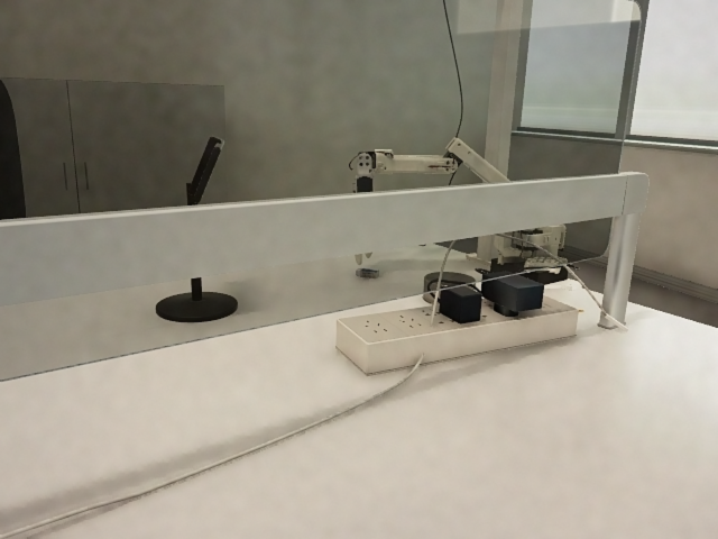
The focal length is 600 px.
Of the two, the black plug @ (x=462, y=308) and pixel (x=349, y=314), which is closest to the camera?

The black plug @ (x=462, y=308).

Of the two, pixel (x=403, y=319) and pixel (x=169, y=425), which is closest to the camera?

Pixel (x=169, y=425).

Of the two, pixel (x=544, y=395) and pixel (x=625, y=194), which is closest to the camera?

Pixel (x=544, y=395).

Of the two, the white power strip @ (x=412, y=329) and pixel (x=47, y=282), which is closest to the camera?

Pixel (x=47, y=282).

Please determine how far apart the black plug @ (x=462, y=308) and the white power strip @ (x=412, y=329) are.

Approx. 65 mm.

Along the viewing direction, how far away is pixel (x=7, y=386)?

Approx. 596 mm.

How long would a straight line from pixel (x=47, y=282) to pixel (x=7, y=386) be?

Approx. 285 mm.

